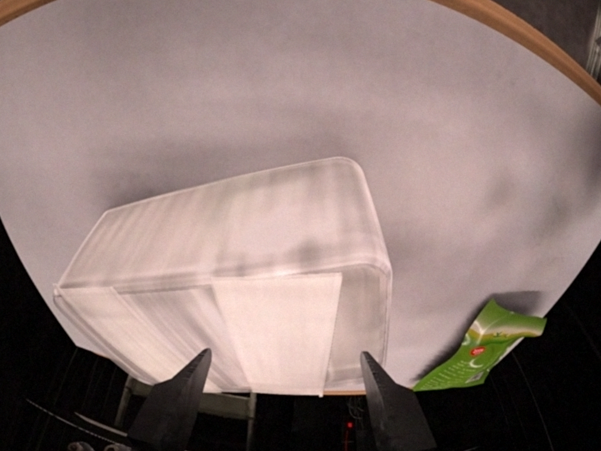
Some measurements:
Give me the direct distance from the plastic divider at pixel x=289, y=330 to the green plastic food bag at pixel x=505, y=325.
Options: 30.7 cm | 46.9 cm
30.7 cm
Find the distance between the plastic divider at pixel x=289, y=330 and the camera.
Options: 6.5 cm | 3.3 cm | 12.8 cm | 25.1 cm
12.8 cm
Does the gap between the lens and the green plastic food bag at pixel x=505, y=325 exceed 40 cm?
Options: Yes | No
No
